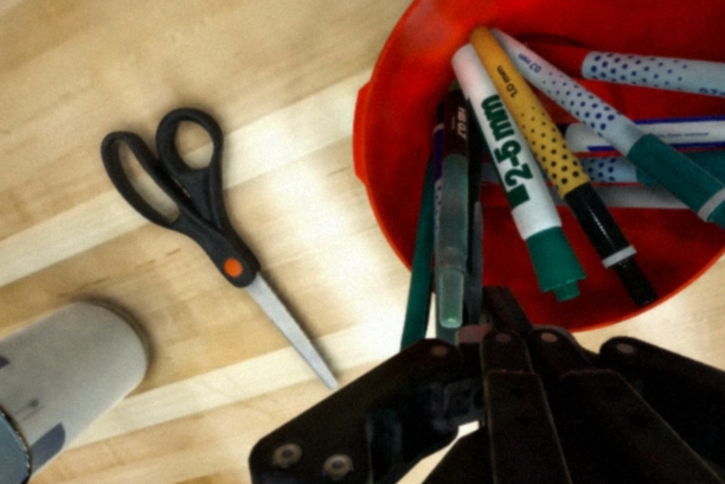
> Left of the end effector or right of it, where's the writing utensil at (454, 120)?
left
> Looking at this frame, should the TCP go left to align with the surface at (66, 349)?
yes
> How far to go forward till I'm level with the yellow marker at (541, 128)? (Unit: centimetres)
approximately 3.3 cm
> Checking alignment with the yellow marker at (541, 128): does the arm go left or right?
right
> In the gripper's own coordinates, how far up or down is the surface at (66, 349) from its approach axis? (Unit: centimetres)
down by 5.9 cm
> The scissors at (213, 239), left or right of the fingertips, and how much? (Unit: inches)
left by 5.6 in
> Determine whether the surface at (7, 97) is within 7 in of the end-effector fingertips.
no
